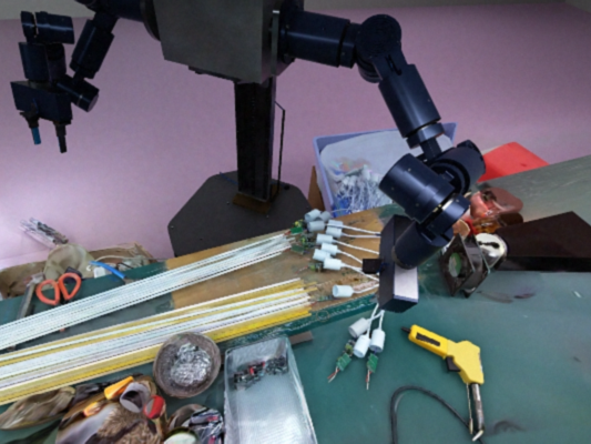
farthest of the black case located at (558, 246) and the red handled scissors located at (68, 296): the black case
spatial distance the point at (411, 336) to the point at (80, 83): 1229 mm
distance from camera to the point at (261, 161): 1441 mm
